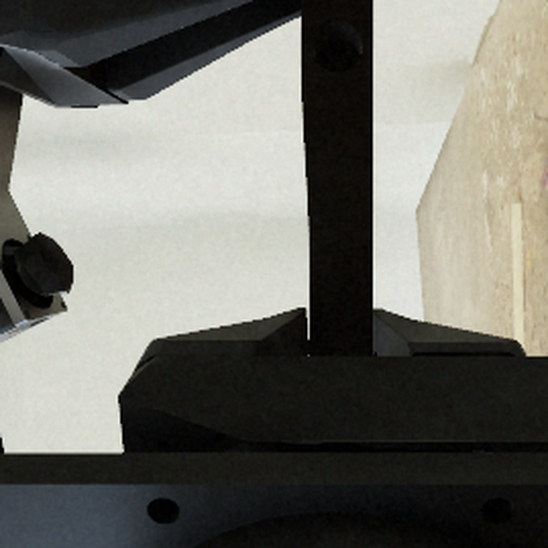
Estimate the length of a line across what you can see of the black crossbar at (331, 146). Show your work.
Real span ≈ 1.7 cm
Opposite edges: (303, 146), (372, 146)
Apparent span = 372 - 303 = 69 px
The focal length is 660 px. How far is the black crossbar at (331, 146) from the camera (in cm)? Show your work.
Distance from the camera = focal length × real span / apparent span = 660 × 1.7 / 69 = 16.3 cm
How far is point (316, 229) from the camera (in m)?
0.169
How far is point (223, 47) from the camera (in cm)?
18.9
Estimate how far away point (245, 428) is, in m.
0.093
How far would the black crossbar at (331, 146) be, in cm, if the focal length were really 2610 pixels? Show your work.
Distance from the camera = focal length × real span / apparent span = 2610 × 1.7 / 69 = 64.3 cm
